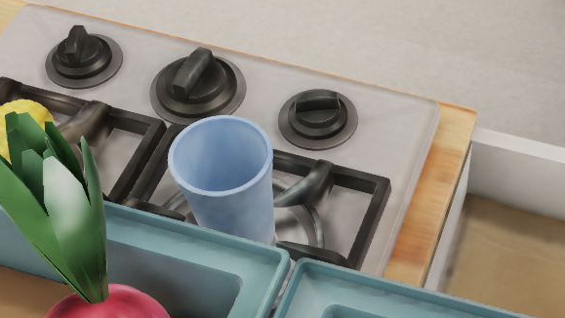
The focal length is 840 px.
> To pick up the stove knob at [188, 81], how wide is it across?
Approximately 2.0 inches.
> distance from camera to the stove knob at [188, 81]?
19.8 inches, roughly.
